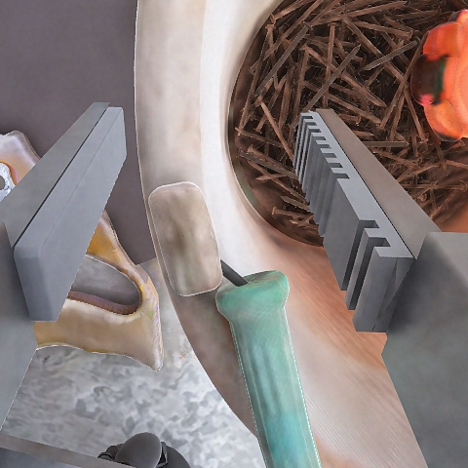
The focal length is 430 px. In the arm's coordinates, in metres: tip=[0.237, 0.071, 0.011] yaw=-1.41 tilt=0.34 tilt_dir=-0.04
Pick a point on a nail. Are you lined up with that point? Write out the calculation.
Nail: pixel (334, 76)
Spot straight below the gripper: (205, 132)
Offset right in the picture ≈ 0.085 m
Offset up in the picture ≈ 0.032 m
Picture right, in the arm's axes = (cos(yaw), sin(yaw)) = (cos(-1.41), sin(-1.41)) = (0.160, -0.987)
Picture up, in the arm's axes = (-sin(yaw), cos(yaw)) = (0.987, 0.160)
Move = offset right · picture right + offset up · picture up = 0.085 · (0.160, -0.987) + 0.032 · (0.987, 0.160) = (0.045, -0.079) m
New position = tip + move = (0.237, 0.071) + (0.045, -0.079) = (0.282, -0.008) m
Length of the move = √(0.045² + (-0.079)²) = 0.091 m
Lined up (within 0.02 m)? 0.091 ≥ 0.02, so no
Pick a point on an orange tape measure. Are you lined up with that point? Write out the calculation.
Orange tape measure: pixel (449, 89)
Spot straight below the gripper: (205, 132)
Offset right in the picture ≈ 0.150 m
Offset up in the picture ≈ 0.025 m
Picture right, in the arm's axes = (cos(yaw), sin(yaw)) = (cos(-1.41), sin(-1.41)) = (0.160, -0.987)
Picture up, in the arm's axes = (-sin(yaw), cos(yaw)) = (0.987, 0.160)
Move = offset right · picture right + offset up · picture up = 0.150 · (0.160, -0.987) + 0.025 · (0.987, 0.160) = (0.049, -0.144) m
New position = tip + move = (0.237, 0.071) + (0.049, -0.144) = (0.286, -0.073) m
Length of the move = √(0.049² + (-0.144)²) = 0.152 m
Lined up (within 0.02 m)? 0.152 ≥ 0.02, so no
